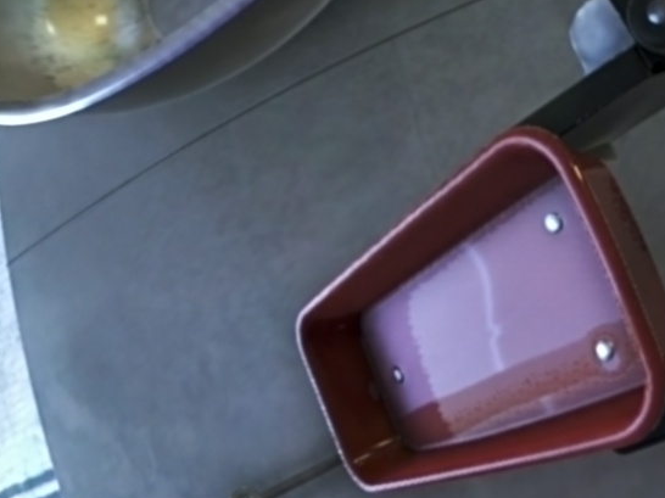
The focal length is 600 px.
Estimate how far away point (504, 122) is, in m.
0.181
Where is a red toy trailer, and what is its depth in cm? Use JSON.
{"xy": [581, 358], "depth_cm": 10.8}
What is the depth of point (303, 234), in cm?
19.5
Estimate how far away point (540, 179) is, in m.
0.106
